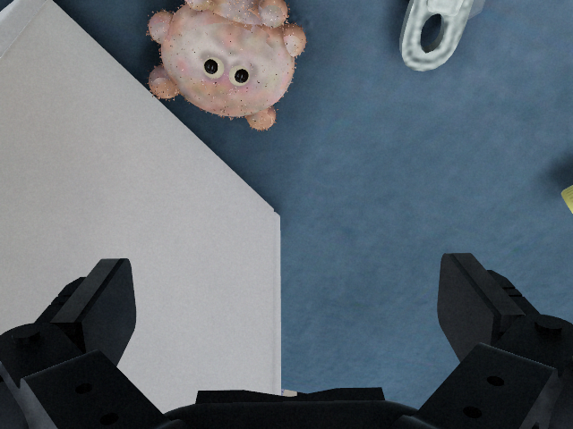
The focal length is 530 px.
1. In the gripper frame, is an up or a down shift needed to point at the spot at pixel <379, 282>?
down
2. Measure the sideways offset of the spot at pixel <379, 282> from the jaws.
right by 78 mm
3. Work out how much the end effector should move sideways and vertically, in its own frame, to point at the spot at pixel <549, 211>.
right by 190 mm and down by 52 mm
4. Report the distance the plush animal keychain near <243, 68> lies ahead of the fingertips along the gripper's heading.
117 mm
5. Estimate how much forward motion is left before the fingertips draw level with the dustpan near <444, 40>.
139 mm
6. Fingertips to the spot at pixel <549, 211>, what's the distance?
294 mm
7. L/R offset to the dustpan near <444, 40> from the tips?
right by 81 mm
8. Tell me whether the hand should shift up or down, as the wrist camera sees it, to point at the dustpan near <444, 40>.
up
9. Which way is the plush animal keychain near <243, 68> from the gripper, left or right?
left
